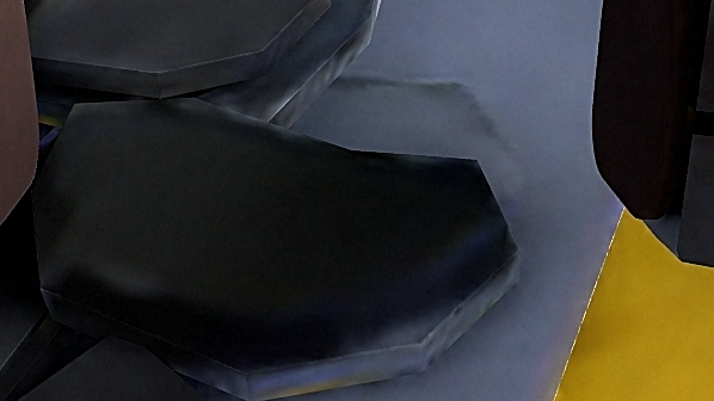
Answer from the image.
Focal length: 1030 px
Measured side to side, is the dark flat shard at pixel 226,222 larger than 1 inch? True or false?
true
